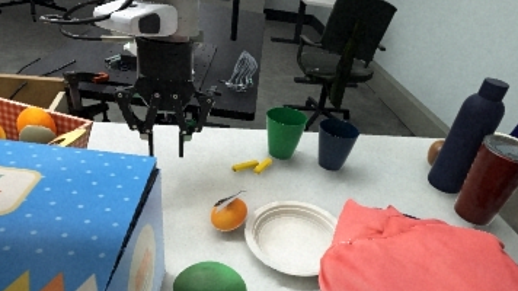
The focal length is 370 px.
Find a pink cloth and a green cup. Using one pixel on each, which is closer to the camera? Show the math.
Pink cloth: pixel (367, 269), depth ≈ 42.5 cm
Green cup: pixel (281, 134), depth ≈ 68.9 cm
Depths: 42.5 < 68.9
Closer to the camera: pink cloth
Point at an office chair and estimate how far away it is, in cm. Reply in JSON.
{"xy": [347, 22], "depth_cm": 213.6}
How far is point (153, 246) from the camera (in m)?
0.381
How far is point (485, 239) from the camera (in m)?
0.555
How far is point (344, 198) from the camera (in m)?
0.667
